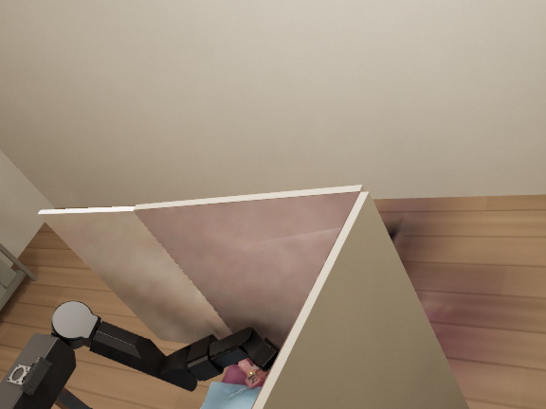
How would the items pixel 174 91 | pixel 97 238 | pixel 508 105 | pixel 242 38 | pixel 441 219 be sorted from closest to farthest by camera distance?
pixel 97 238 → pixel 508 105 → pixel 242 38 → pixel 441 219 → pixel 174 91

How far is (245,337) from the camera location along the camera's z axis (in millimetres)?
1673

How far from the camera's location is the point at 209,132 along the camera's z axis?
10.939 feet

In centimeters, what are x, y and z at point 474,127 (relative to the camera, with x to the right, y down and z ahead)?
(88.2, -33.9, 266.4)

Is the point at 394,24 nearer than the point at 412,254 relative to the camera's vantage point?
Yes

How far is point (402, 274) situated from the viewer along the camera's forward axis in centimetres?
130.4

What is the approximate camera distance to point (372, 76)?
2.646 m

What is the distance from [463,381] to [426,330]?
107.5 cm

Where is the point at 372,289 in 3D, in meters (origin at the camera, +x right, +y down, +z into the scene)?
(0.196, 0.169, 1.194)

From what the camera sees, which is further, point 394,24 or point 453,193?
point 453,193

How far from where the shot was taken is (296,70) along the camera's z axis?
277.2 centimetres

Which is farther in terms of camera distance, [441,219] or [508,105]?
[441,219]

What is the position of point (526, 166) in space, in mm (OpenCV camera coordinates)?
(1131, -172, 2727)

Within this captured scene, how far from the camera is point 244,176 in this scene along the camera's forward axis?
353.1 centimetres

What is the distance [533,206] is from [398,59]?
37.25 inches

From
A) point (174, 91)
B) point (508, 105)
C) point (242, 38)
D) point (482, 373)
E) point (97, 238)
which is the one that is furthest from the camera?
point (174, 91)

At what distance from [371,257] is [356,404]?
0.287 metres

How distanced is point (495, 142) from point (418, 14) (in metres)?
0.711

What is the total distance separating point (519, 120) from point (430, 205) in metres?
0.663

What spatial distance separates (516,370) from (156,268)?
4.802 ft

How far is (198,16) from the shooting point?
273.1 cm

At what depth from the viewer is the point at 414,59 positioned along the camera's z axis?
8.215 feet

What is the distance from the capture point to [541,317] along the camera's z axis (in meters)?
2.406
